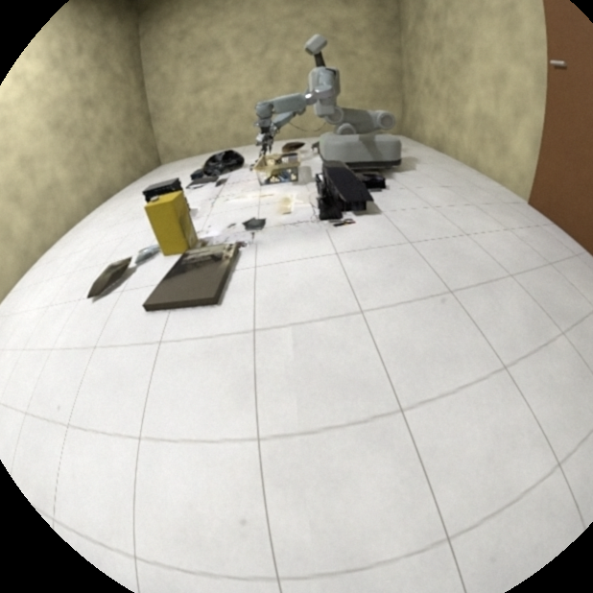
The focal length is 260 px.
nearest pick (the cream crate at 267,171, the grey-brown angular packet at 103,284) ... The grey-brown angular packet
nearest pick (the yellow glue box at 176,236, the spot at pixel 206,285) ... The spot at pixel 206,285
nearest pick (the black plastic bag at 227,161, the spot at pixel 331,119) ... The spot at pixel 331,119
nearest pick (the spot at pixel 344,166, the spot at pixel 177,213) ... The spot at pixel 177,213
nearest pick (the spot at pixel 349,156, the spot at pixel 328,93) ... The spot at pixel 328,93
